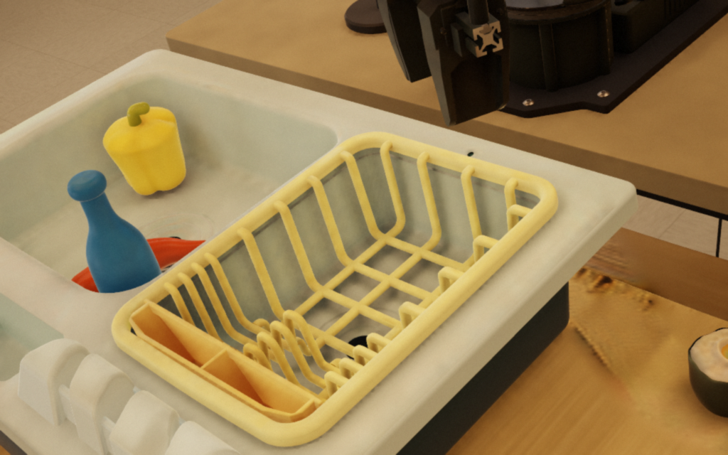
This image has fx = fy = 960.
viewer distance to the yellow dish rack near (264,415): 370 mm
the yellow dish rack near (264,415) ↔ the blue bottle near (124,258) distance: 132 mm
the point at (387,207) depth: 541 mm
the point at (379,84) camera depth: 796 mm
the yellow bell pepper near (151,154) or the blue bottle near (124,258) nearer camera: The blue bottle
